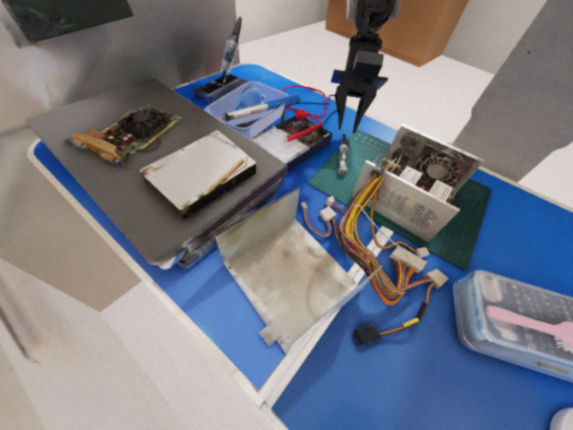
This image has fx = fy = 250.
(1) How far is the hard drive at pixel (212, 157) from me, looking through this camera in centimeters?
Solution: roughly 38.6 cm
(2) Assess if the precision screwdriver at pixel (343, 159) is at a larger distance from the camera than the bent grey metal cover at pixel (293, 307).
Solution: yes
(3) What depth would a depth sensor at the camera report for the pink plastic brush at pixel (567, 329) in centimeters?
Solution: roughly 27.0 cm
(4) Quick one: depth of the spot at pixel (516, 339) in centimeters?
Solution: roughly 27.8 cm
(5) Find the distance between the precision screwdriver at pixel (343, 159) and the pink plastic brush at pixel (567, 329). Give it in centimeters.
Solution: roughly 37.5 cm
